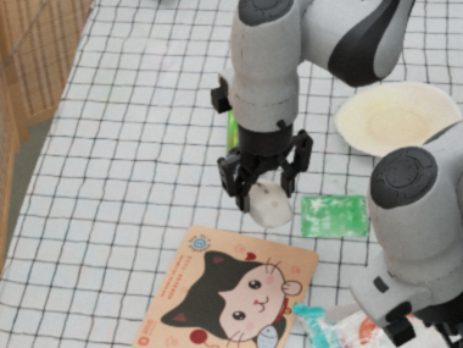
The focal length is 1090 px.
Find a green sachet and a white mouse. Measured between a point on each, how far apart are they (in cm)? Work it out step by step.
Green sachet: pixel (342, 210), depth: about 168.1 cm
White mouse: pixel (267, 211), depth: about 155.2 cm
Offset in the image plane: about 13.9 cm
Depth offset = 168.1 - 155.2 = 12.9 cm
Total distance = sqrt(offset in the image plane^2 + depth offset^2) = sqrt(13.9^2 + 12.9^2) = 19.0 cm
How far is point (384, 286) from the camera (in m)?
1.193
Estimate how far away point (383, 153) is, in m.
1.736
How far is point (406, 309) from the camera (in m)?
1.187
